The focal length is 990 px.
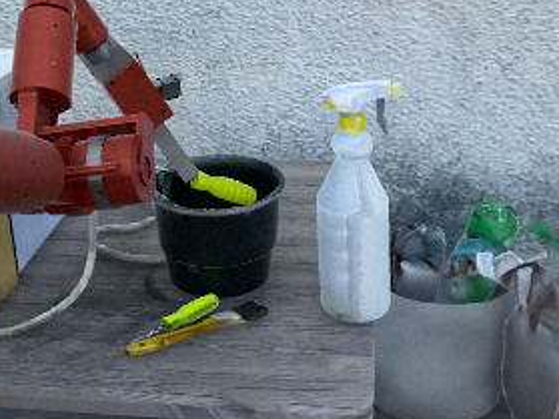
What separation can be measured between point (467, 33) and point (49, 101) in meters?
1.252

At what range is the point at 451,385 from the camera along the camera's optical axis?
197.3 cm

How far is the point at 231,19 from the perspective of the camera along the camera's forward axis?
202.2cm

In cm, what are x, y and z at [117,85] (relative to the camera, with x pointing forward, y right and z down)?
(100.5, -16.6, -12.8)

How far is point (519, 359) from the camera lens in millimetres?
1874

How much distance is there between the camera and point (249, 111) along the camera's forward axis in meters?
2.102

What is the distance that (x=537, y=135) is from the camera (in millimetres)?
2077

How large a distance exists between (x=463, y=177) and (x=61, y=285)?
3.667ft

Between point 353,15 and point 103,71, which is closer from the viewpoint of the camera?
point 103,71

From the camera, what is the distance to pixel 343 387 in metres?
1.046

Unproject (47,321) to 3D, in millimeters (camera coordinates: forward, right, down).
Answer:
(1160, -276, 134)

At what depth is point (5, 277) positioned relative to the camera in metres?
1.207

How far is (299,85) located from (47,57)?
119.8 cm

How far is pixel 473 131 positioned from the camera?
2.084 meters

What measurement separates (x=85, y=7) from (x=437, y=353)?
115.7cm
